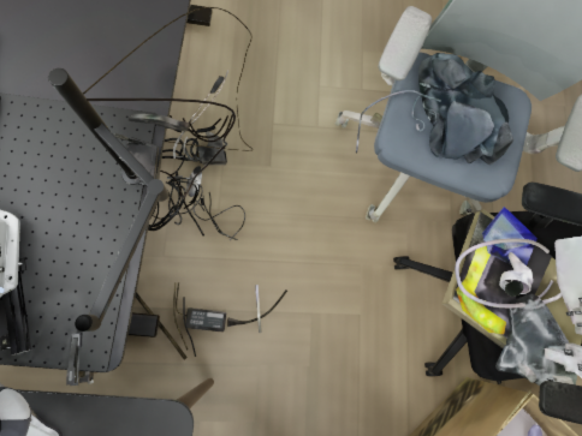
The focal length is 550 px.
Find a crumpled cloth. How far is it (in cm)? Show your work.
Position in the image: (462, 125)
Edge pixels: (433, 154), (442, 52)
Apparent size = sqrt((442 - 433)^2 + (154 - 52)^2) = 102 px
Real size: about 32.5 cm
Depth = focal length * real size / apparent size = 550 * 32.5 / 102 = 175.2 cm
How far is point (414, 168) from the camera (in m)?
1.734
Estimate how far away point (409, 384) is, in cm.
199.4
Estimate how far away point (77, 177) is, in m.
1.285
